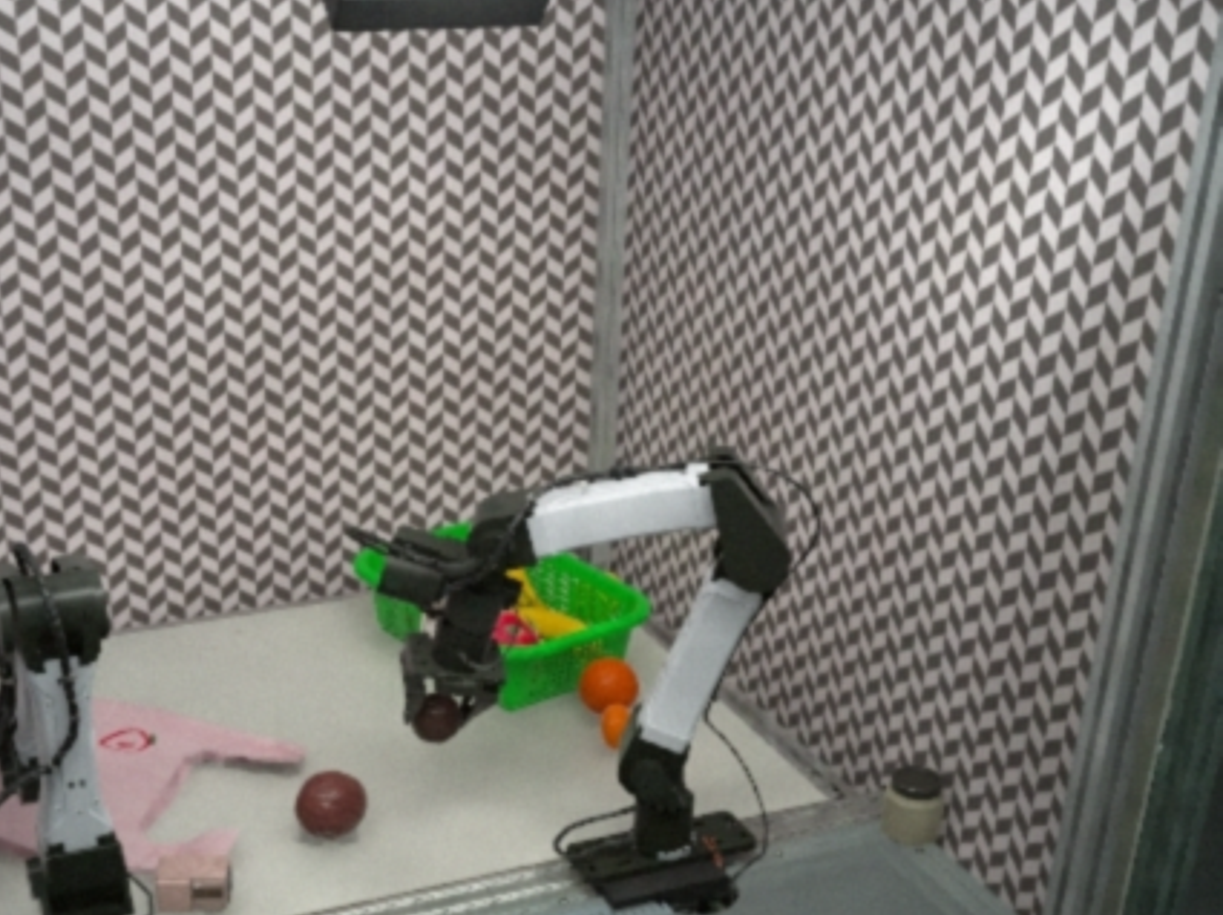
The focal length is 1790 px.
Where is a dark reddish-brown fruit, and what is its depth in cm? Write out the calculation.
Pixel: (338, 809)
Edge pixels: (294, 805), (368, 805)
Size in pixels = 368 − 294 = 74 px
Physical size ≈ 8.0 cm
Depth = focal length × physical size ÷ size in pixels = 1790 × 8.0 ÷ 74 = 193.5 cm
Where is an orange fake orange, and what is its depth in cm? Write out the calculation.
Pixel: (594, 689)
Edge pixels: (578, 687), (638, 687)
Size in pixels = 638 − 578 = 60 px
Physical size ≈ 7.3 cm
Depth = focal length × physical size ÷ size in pixels = 1790 × 7.3 ÷ 60 = 217.8 cm
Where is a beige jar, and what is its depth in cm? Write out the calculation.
Pixel: (902, 824)
Edge pixels: (882, 814), (940, 820)
Size in pixels = √((940 − 882)² + (820 − 814)²) = 58 px
Physical size ≈ 6.2 cm
Depth = focal length × physical size ÷ size in pixels = 1790 × 6.2 ÷ 58 = 191.3 cm
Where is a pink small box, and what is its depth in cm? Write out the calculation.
Pixel: (182, 884)
Edge pixels: (156, 883), (232, 883)
Size in pixels = 232 − 156 = 76 px
Physical size ≈ 7.6 cm
Depth = focal length × physical size ÷ size in pixels = 1790 × 7.6 ÷ 76 = 179.0 cm
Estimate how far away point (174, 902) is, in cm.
181.2
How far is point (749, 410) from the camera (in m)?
2.21
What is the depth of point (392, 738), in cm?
215.1
